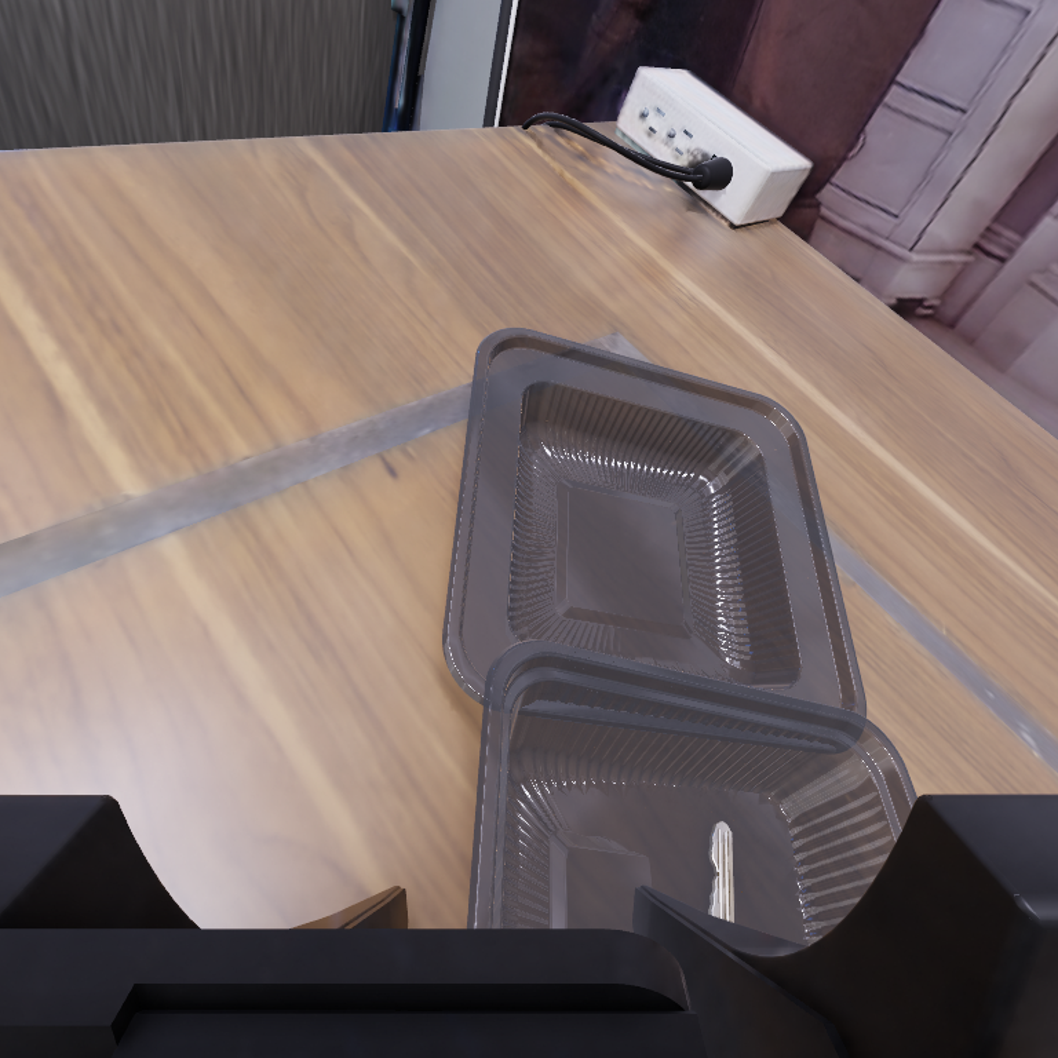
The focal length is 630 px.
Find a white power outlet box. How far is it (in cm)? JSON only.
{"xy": [661, 102], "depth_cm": 47.7}
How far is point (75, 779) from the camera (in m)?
0.162
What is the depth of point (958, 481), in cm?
37.1
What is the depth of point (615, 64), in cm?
57.1
